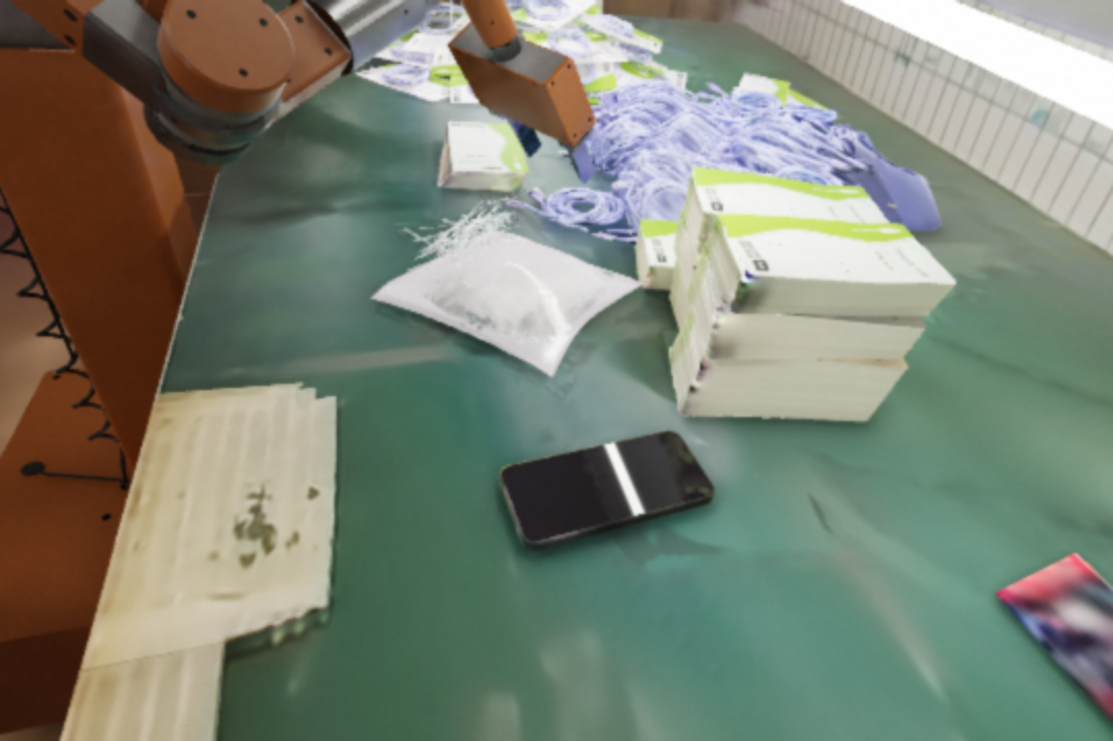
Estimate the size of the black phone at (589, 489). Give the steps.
Actual size ≈ 15.7 cm
Edge pixels: (510, 511), (697, 460)
Size in pixels = √((697 − 510)² + (511 − 460)²) = 194 px
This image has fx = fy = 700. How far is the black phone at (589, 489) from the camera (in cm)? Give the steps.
Distance from the camera = focal length × actual size / size in pixels = 700 × 15.7 / 194 = 56.6 cm
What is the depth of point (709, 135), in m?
1.007
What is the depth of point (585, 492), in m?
0.531
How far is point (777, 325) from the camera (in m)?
0.573
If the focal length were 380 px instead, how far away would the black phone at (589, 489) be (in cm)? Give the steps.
Distance from the camera = focal length × actual size / size in pixels = 380 × 15.7 / 194 = 30.8 cm
